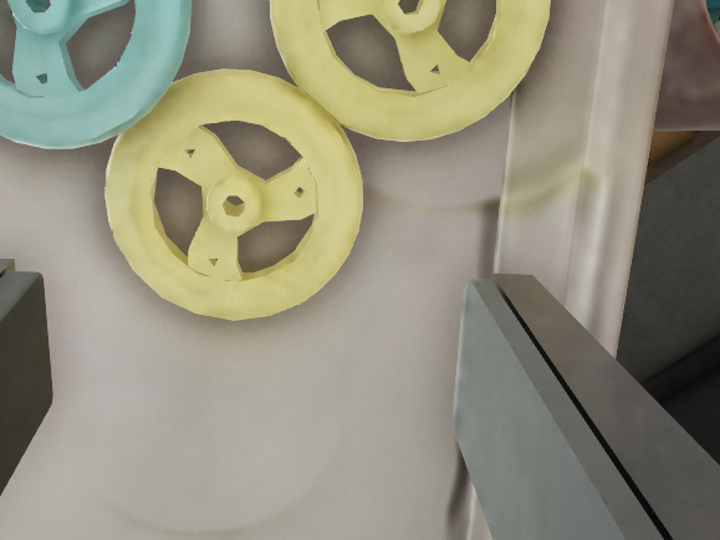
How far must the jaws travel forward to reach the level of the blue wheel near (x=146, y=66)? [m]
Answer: 0.015 meters.
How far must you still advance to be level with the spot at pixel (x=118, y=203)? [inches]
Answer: 0.7 inches.
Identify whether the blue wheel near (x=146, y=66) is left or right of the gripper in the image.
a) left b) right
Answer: a
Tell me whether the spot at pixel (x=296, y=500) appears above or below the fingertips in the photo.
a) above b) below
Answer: b
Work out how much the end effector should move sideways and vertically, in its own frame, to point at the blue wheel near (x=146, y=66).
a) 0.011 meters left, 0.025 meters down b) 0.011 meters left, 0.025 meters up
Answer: b
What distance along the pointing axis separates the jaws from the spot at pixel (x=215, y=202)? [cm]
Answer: 1.8 centimeters.
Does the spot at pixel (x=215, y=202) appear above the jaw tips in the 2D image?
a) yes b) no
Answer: a
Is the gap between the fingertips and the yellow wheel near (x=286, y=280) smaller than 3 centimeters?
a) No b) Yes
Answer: b
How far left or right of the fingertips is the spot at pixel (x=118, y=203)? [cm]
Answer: 1.6 centimeters left.
